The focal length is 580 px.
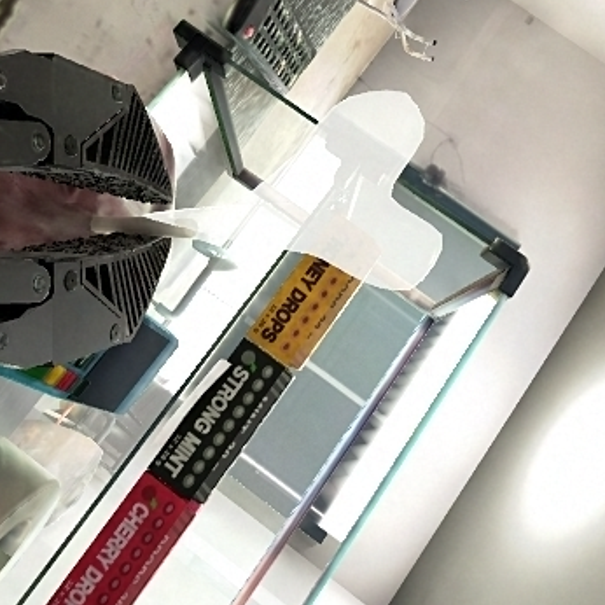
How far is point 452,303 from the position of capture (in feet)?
1.461

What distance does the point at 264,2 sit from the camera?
0.353 meters

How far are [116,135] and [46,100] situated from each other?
2.9 centimetres

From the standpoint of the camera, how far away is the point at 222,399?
38.0 centimetres

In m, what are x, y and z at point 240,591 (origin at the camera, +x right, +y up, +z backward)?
(-0.048, -0.229, -0.486)

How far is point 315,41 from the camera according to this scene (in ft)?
1.713

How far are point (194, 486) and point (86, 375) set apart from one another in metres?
0.102

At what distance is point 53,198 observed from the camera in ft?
0.627

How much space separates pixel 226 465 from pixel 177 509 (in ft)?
0.126

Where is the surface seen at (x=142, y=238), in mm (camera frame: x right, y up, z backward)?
(-50, 21, -184)

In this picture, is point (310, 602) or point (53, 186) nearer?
point (53, 186)

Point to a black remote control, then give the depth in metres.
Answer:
[271, 32], 0.386 metres

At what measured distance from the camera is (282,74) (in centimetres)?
45.6

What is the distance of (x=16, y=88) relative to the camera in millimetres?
115

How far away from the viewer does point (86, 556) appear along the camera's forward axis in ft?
1.212

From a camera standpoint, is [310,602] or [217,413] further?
[217,413]

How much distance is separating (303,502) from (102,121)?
0.411m
